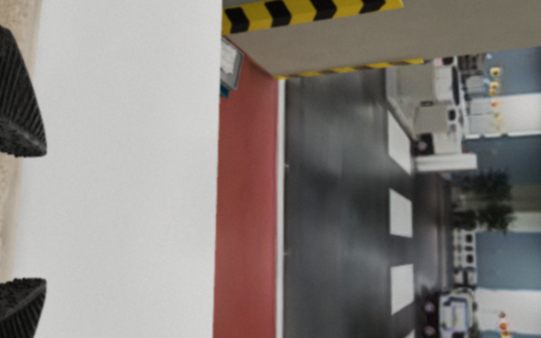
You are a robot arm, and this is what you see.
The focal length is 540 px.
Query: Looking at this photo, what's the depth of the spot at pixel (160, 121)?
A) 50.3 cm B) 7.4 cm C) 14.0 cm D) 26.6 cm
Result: A
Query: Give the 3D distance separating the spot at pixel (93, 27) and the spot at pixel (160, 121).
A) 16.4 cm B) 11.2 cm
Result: B
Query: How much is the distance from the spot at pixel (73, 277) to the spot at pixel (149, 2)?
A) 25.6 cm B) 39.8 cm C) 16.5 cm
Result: A
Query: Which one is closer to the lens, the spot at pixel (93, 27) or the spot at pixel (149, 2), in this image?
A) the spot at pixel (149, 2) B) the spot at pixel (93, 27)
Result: B
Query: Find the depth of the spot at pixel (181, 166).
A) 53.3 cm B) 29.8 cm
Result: A
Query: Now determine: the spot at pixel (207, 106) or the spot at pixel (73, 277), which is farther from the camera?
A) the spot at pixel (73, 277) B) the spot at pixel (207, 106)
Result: B
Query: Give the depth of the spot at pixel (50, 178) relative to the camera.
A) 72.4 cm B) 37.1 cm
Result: B
